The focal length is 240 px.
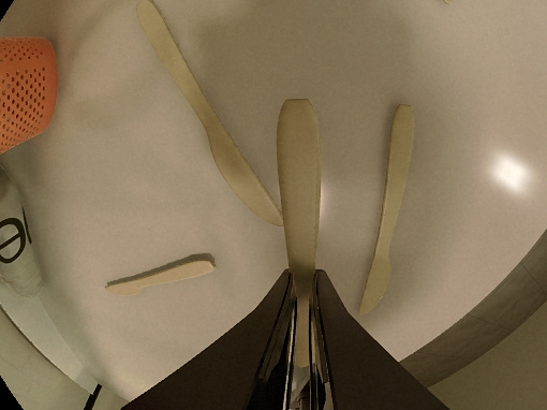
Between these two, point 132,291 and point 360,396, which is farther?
point 132,291

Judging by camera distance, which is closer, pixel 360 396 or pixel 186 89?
pixel 360 396

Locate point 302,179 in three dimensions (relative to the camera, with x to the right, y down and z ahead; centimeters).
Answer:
(0.9, -0.8, 7.2)

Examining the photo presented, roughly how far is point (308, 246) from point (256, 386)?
54 millimetres

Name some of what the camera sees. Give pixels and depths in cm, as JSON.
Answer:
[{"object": "cream knife", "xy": [405, 137], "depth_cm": 10.3}]

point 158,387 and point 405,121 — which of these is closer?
point 158,387

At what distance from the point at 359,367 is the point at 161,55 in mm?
147

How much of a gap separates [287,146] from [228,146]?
0.060 metres

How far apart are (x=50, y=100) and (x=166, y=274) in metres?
0.163

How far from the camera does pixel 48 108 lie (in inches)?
4.45

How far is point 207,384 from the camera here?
0.034m

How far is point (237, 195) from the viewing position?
0.133 m

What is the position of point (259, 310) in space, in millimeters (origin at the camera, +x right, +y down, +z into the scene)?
(-5, 30, 63)

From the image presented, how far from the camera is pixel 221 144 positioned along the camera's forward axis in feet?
0.392

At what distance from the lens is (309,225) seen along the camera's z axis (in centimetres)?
7.9

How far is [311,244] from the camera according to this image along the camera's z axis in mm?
83

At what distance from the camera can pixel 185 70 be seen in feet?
0.336

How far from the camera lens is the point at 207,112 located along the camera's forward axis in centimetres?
11.2
